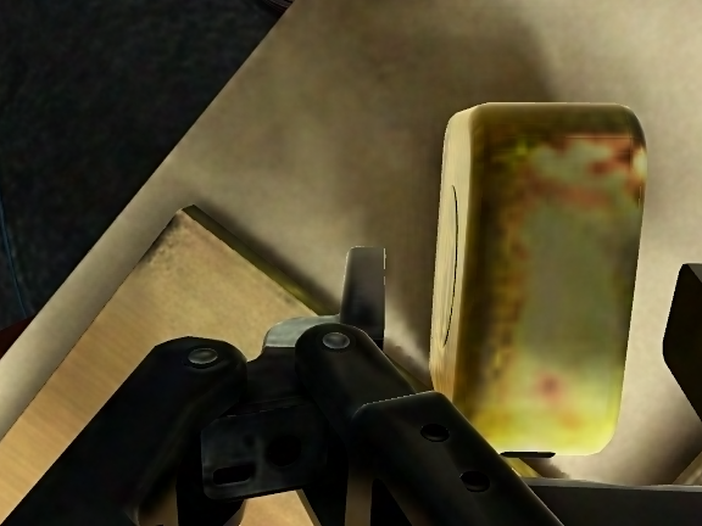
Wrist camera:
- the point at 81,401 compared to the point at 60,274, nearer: the point at 81,401
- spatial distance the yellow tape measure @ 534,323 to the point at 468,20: 95 mm
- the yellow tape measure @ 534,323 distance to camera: 154 mm
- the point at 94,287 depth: 228 mm
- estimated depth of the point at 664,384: 227 mm
